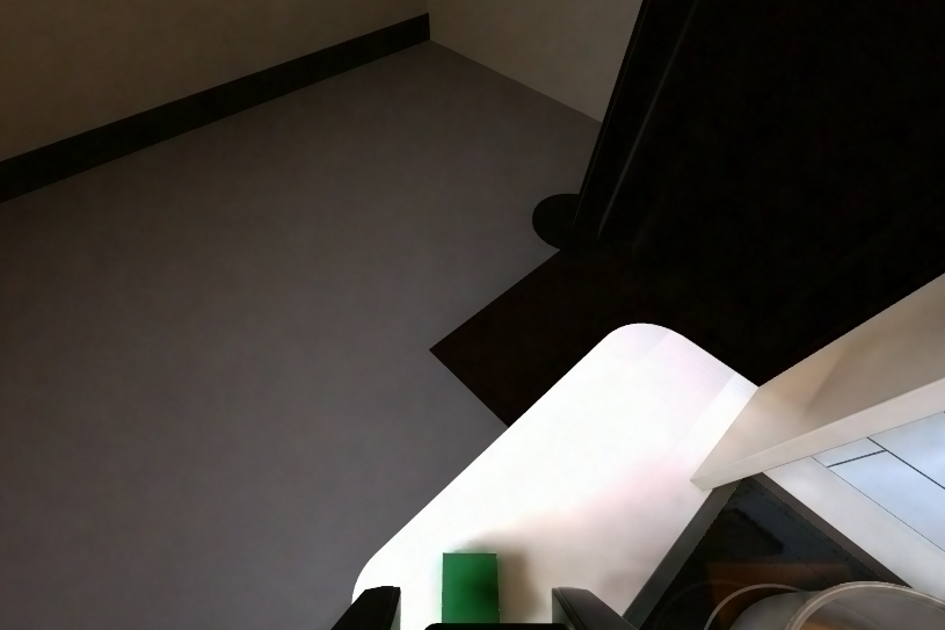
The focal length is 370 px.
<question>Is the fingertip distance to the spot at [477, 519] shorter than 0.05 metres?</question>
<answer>nope</answer>
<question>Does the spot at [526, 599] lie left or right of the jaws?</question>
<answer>right</answer>
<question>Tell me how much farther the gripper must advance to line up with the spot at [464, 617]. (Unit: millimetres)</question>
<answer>about 39 millimetres</answer>
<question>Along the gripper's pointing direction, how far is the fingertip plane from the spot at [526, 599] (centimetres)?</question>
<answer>about 7 centimetres</answer>
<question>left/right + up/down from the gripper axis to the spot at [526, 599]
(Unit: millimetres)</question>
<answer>32 millimetres to the right and 36 millimetres down</answer>
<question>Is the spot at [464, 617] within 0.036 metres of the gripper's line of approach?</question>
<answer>yep</answer>
